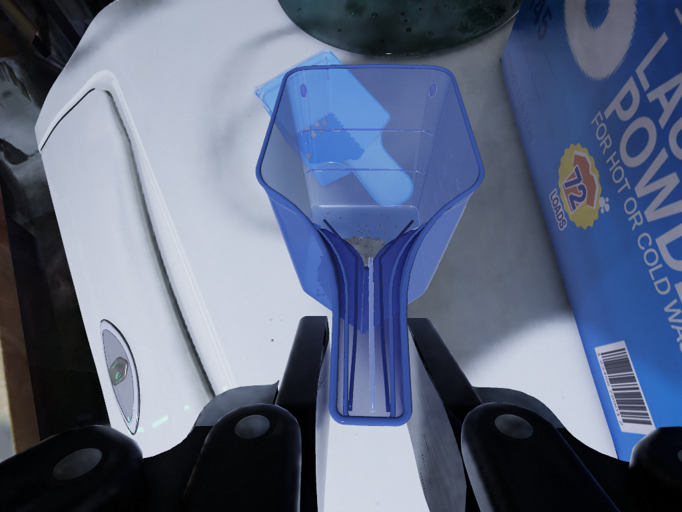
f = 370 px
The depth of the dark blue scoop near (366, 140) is 16.4 centimetres.
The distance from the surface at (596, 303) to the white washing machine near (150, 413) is 29.8 centimetres.
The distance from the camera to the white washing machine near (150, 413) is 27.2 centimetres.
